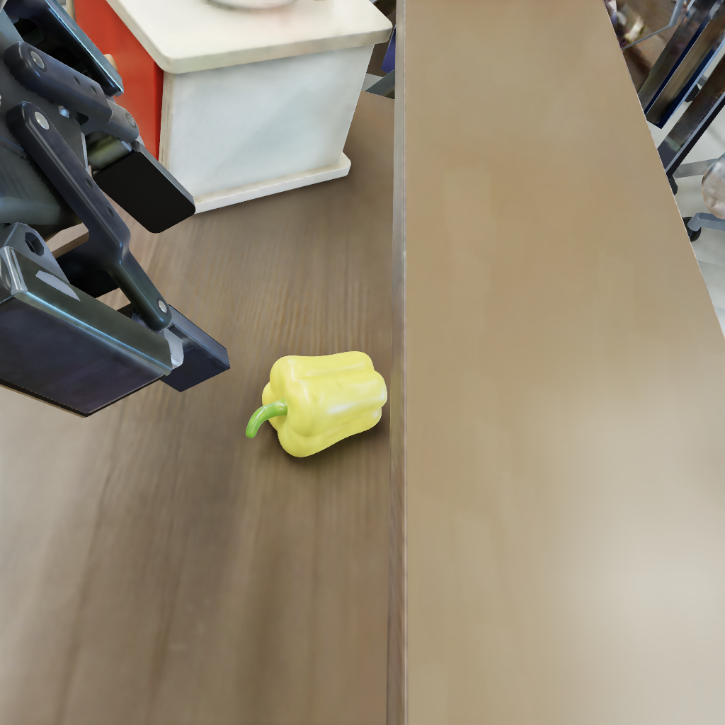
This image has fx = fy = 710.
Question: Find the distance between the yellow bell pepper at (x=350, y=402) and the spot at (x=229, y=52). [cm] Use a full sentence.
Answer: The distance from the yellow bell pepper at (x=350, y=402) to the spot at (x=229, y=52) is 19.2 centimeters.

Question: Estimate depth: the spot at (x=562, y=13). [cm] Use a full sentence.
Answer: Along the camera's viewing axis, the spot at (x=562, y=13) is 46.8 centimeters out.

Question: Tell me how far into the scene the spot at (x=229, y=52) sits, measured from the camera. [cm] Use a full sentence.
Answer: In this image, the depth of the spot at (x=229, y=52) is roughly 36.8 centimeters.

